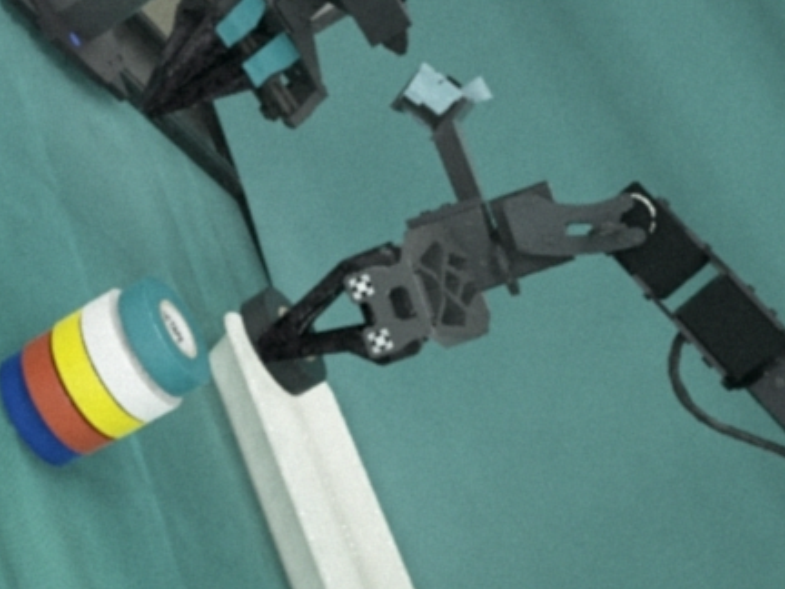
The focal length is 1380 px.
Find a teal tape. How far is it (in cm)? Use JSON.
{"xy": [169, 359], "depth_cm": 76.4}
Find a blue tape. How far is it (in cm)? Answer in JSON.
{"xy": [60, 455], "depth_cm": 79.9}
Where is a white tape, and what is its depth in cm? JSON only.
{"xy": [131, 386], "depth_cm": 76.3}
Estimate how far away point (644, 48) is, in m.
1.42
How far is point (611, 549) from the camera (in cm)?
126.4
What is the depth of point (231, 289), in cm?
135.7
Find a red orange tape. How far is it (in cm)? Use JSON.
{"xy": [77, 435], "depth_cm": 78.0}
